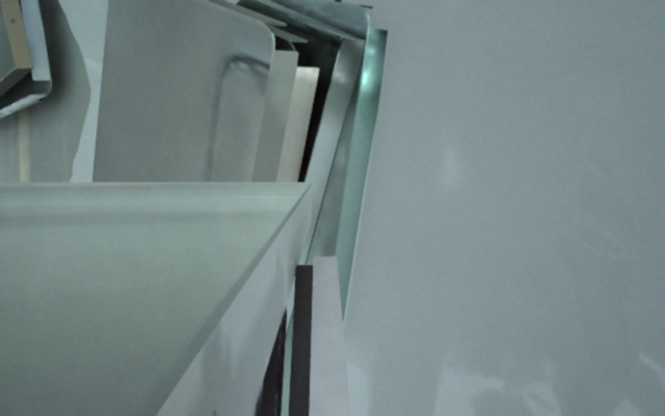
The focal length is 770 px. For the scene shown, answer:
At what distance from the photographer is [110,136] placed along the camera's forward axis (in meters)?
0.419

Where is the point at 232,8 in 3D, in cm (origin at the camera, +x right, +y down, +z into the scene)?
(-4.3, -8.5, 32.9)

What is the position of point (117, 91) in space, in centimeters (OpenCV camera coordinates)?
(-11.4, -6.2, 40.8)

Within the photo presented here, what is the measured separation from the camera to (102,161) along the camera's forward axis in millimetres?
430

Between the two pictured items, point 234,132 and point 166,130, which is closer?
point 234,132

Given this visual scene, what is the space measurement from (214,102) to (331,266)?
22.3 centimetres

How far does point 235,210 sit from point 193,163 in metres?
0.246

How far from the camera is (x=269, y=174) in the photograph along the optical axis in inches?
13.06

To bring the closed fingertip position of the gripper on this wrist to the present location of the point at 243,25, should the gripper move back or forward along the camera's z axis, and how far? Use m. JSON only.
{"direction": "forward", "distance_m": 0.182}

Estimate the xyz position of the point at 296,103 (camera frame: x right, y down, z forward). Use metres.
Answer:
(-0.015, -0.044, 0.327)

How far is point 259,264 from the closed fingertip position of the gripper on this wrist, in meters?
0.070

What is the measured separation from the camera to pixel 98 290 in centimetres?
4.8

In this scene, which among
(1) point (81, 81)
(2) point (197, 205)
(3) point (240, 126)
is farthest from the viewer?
(1) point (81, 81)

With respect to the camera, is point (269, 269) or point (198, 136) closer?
point (269, 269)

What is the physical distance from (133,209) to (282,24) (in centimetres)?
21.0

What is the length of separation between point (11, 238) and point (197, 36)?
0.281m

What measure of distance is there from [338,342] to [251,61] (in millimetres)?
217

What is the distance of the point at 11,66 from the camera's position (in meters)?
0.566

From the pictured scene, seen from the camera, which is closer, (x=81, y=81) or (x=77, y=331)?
(x=77, y=331)

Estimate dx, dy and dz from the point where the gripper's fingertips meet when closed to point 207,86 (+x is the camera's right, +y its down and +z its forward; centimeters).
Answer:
(-4.9, -6.8, 20.7)

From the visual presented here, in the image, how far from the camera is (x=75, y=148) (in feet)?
1.855

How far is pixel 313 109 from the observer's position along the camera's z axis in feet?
1.145

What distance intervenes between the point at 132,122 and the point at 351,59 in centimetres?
13.7

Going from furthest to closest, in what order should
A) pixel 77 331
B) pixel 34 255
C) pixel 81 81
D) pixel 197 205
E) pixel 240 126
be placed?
pixel 81 81 > pixel 240 126 > pixel 197 205 > pixel 34 255 > pixel 77 331

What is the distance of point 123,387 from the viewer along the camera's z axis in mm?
28

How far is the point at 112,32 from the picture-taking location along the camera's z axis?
1.332 feet
